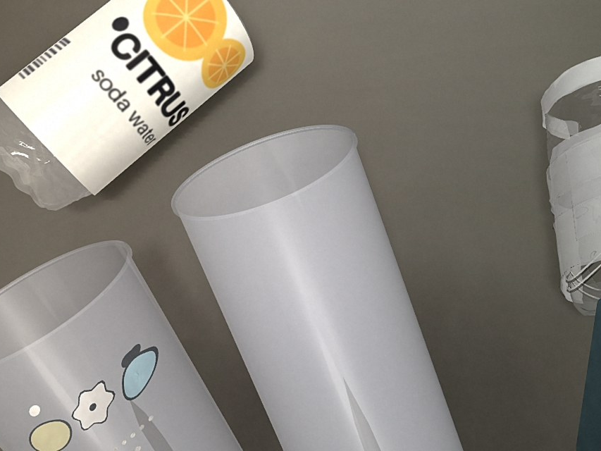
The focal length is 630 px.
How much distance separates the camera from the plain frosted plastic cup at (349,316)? 213 mm
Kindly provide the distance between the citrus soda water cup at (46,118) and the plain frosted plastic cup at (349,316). 146 mm
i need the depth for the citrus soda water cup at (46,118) 253 mm
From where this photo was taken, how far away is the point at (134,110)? 266 mm
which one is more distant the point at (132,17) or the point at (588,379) the point at (132,17)
